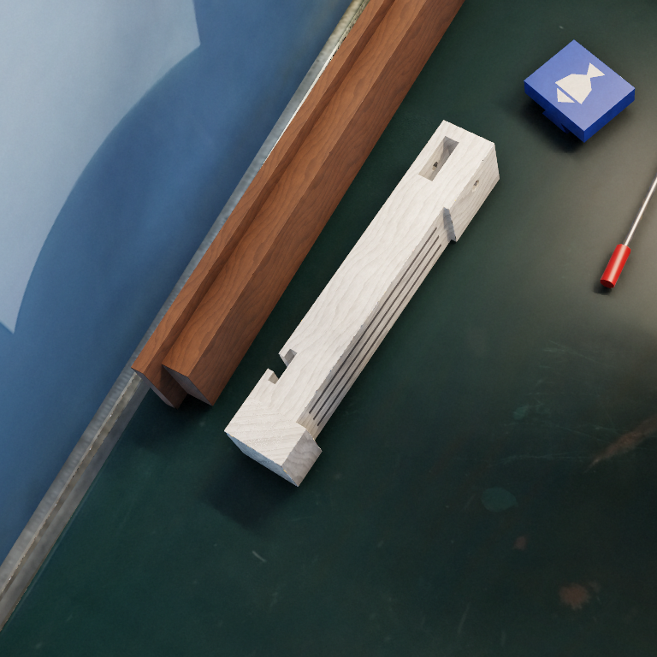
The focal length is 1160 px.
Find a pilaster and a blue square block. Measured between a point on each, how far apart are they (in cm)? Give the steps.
Pilaster: pixel (410, 221), depth ≈ 70.5 cm
Blue square block: pixel (601, 94), depth ≈ 74.4 cm
Gap across the image ≈ 14.9 cm
Depth gap = 74.4 - 70.5 = 3.9 cm
Distance = √(gap across the image² + depth gap²) = √(14.9² + 3.9²) = 15.4 cm
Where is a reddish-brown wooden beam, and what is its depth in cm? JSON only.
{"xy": [233, 317], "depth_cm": 69.9}
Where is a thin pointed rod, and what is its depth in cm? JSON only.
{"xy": [624, 250], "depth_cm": 71.1}
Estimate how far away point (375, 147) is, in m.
0.781
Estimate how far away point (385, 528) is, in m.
0.674
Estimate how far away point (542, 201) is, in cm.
74.4
